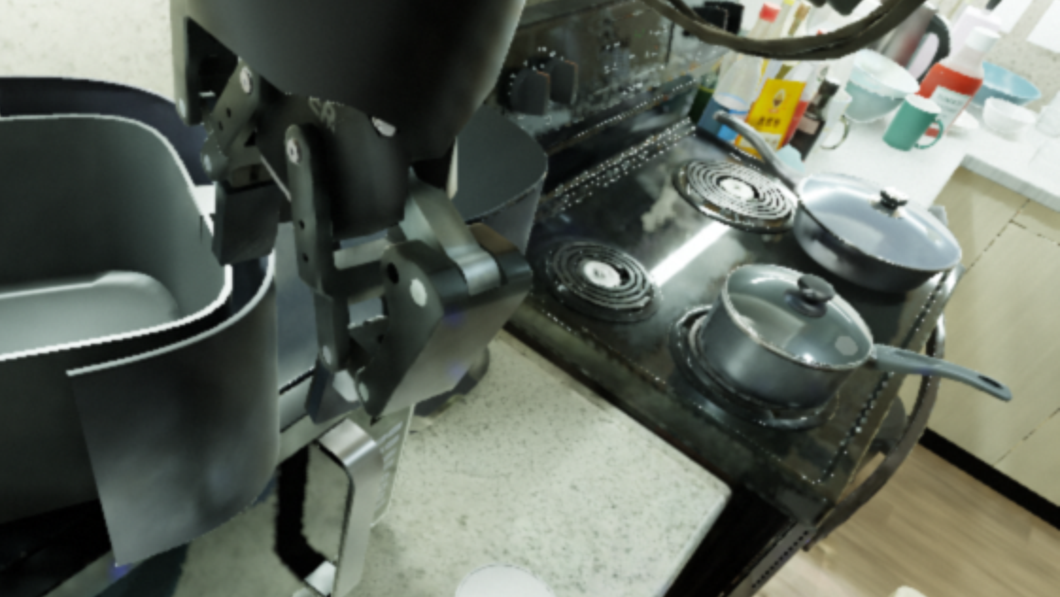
Input: Please estimate the real-world length of the clear glass lid located at (839, 335), taking its longest visible dimension.
Output: roughly 19.3 cm
Input: Need the farther of the dark pot and the dark frying pan located at (841, 257) from the camera.
Output: the dark frying pan
Input: Estimate the distance from the camera to the clear glass lid located at (839, 335).
Output: roughly 89.0 cm
Input: Measure the straight-line distance from the dark pot located at (766, 373) to the dark frying pan located at (841, 257).
Output: roughly 38.5 cm
